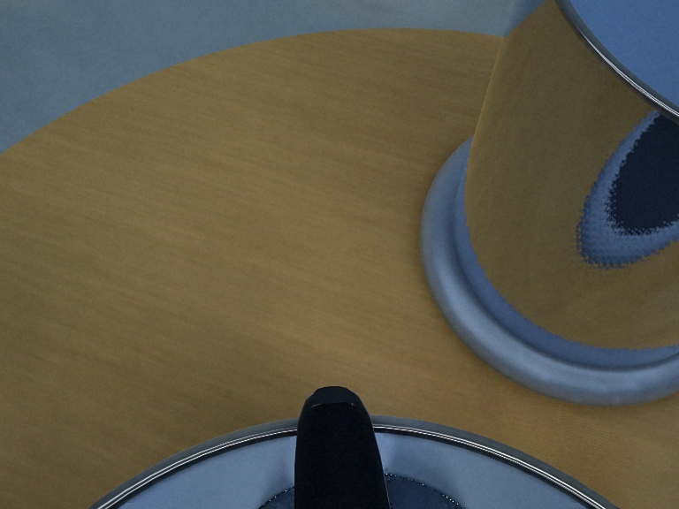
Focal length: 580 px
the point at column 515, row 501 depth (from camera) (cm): 12.3
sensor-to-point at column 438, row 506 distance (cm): 21.1
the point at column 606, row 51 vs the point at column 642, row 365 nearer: point at column 606, row 51
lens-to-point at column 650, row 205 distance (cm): 13.5
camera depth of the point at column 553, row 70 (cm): 13.5
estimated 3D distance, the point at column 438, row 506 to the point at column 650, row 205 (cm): 13.4
